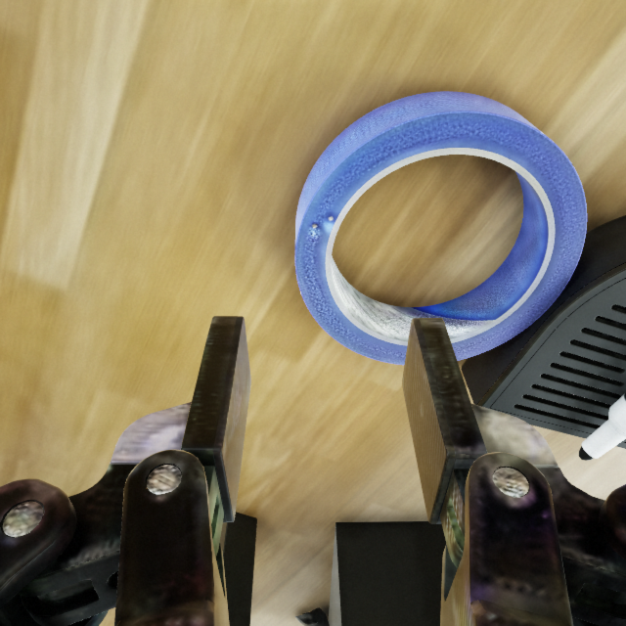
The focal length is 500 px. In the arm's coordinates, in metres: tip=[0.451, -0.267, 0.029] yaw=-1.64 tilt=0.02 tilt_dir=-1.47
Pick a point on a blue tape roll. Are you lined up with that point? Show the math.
Blue tape roll: at (541, 252)
Where the gripper would land: (319, 225)
Offset right in the image ≈ 0.081 m
Offset up in the image ≈ -0.012 m
Image right, in the arm's axes = (cos(yaw), sin(yaw)) = (cos(-1.64), sin(-1.64)) = (-0.069, -0.998)
Image up, in the arm's axes = (-sin(yaw), cos(yaw)) = (0.998, -0.069)
Move = offset right × image right + offset up × image up = 0.081 × (-0.069, -0.998) + (-0.012) × (0.998, -0.069) = (-0.018, -0.080) m
Goal = tip + move = (0.451, -0.267) + (-0.018, -0.080) = (0.433, -0.347) m
Distance to move = √((-0.018)² + (-0.080)²) = 0.082 m
Lined up (within 0.02 m)? 0.082 ≥ 0.02, so no
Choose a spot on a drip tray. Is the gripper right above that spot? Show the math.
Drip tray: at (598, 304)
Where the gripper would land: (319, 225)
Offset right in the image ≈ 0.103 m
Offset up in the image ≈ -0.030 m
Image right, in the arm's axes = (cos(yaw), sin(yaw)) = (cos(-1.64), sin(-1.64)) = (-0.069, -0.998)
Image up, in the arm's axes = (-sin(yaw), cos(yaw)) = (0.998, -0.069)
Move = offset right × image right + offset up × image up = 0.103 × (-0.069, -0.998) + (-0.030) × (0.998, -0.069) = (-0.037, -0.101) m
Goal = tip + move = (0.451, -0.267) + (-0.037, -0.101) = (0.414, -0.368) m
Distance to move = √((-0.037)² + (-0.101)²) = 0.108 m
Lined up (within 0.02 m)? 0.108 ≥ 0.02, so no
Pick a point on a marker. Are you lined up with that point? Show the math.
Marker: at (603, 439)
Where the gripper would land: (319, 225)
Offset right in the image ≈ 0.123 m
Offset up in the image ≈ -0.094 m
Image right, in the arm's axes = (cos(yaw), sin(yaw)) = (cos(-1.64), sin(-1.64)) = (-0.069, -0.998)
Image up, in the arm's axes = (-sin(yaw), cos(yaw)) = (0.998, -0.069)
Move = offset right × image right + offset up × image up = 0.123 × (-0.069, -0.998) + (-0.094) × (0.998, -0.069) = (-0.102, -0.116) m
Goal = tip + move = (0.451, -0.267) + (-0.102, -0.116) = (0.349, -0.383) m
Distance to move = √((-0.102)² + (-0.116)²) = 0.154 m
Lined up (within 0.02 m)? 0.154 ≥ 0.02, so no
